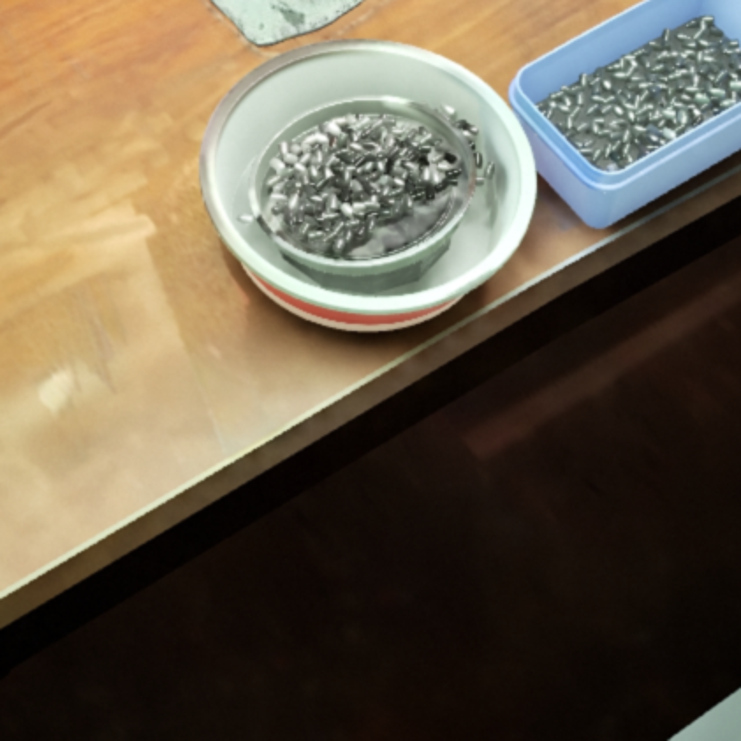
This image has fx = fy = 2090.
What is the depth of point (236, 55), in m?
1.001
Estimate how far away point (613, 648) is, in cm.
164.2
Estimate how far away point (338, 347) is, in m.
0.906
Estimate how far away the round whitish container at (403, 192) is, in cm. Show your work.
Real size ≈ 10.1 cm
Edge pixels: (248, 185), (475, 185)
Apparent size = 475 - 248 = 227 px
Depth = focal length × real size / apparent size = 2090 × 10.1 / 227 = 93.0 cm
